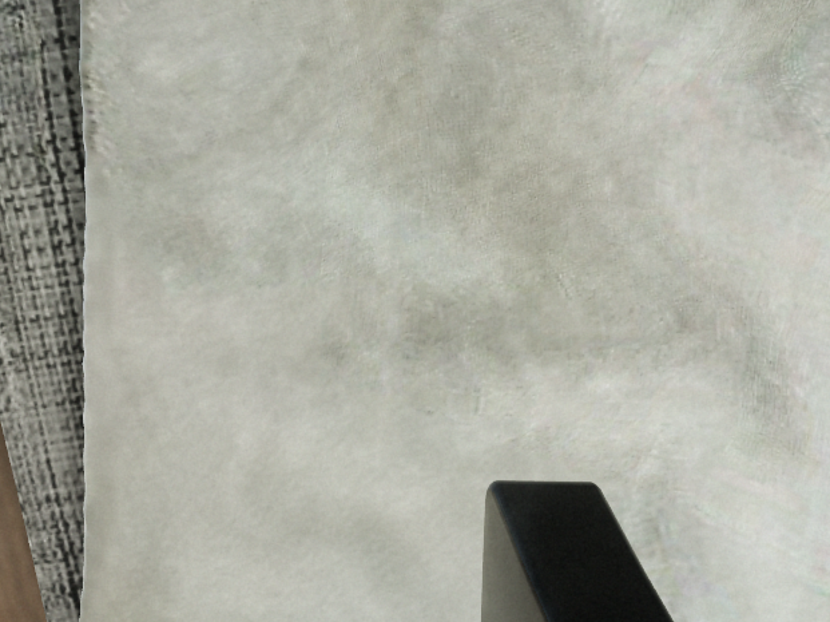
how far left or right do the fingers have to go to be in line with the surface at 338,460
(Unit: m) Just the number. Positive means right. +0.020
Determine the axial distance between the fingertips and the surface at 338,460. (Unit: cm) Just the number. 12.5
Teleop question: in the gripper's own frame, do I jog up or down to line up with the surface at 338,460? down
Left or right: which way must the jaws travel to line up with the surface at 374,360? right
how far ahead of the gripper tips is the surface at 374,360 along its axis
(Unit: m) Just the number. 0.127
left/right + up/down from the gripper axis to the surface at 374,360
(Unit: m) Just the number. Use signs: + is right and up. (+0.027, -0.038)
